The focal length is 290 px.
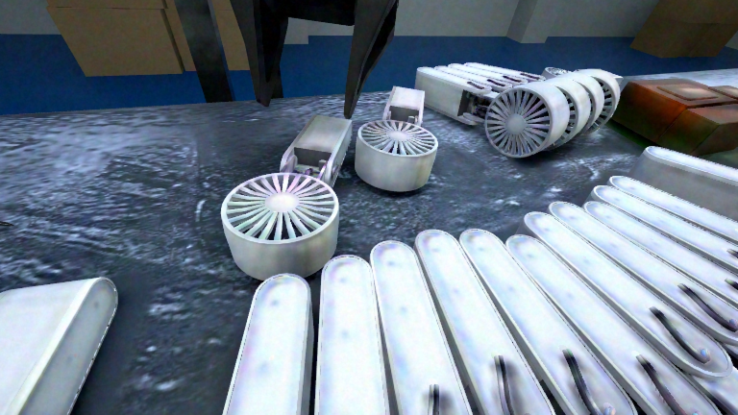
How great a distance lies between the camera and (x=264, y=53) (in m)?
0.201

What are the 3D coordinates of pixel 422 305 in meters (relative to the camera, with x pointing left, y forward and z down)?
(-0.023, 0.125, 0.043)

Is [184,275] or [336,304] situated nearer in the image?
[336,304]

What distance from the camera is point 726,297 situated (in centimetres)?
13.7

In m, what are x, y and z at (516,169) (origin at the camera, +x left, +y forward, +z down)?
(-0.143, 0.280, -0.037)

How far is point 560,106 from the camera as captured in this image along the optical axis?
0.833 ft

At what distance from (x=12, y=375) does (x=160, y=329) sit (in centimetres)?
4.9

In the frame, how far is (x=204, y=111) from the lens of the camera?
0.306 metres

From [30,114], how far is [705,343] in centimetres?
50.9

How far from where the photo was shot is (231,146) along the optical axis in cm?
26.6

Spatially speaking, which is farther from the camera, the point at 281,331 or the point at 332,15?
the point at 332,15

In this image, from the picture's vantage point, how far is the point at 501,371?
0.340 feet

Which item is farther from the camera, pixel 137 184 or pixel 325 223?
pixel 137 184

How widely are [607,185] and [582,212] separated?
0.056 meters

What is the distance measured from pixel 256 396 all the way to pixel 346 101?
15.7 cm

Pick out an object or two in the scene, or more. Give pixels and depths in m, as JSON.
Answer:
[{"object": "white fan", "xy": [290, 231], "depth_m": 0.153}]

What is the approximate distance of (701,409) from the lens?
0.101m

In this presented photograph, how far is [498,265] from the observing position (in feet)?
0.477
